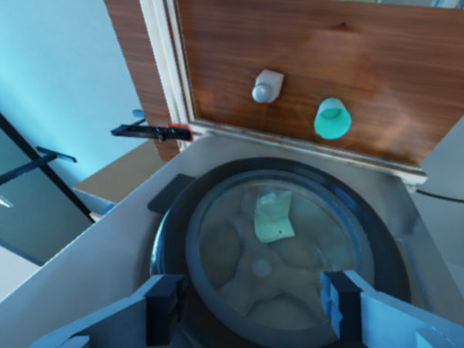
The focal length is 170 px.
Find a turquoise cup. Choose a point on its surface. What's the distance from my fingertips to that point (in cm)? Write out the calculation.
Where the fingertips would meet: at (254, 286), depth ≈ 8.2 cm
Turquoise cup: at (330, 110), depth ≈ 29.9 cm
Ahead = object depth - fingertip depth = 29.9 - 8.2 = 21.7 cm
Right of the fingertips ≈ 13.1 cm
Down from the fingertips ≈ -16.4 cm
Straight-line distance = √(ahead² + right² + down²) = √(21.7² + 13.1² + (-16.4)²) = 30.2 cm
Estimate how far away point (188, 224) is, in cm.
17.6
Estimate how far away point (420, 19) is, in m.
0.21
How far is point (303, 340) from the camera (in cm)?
11.7
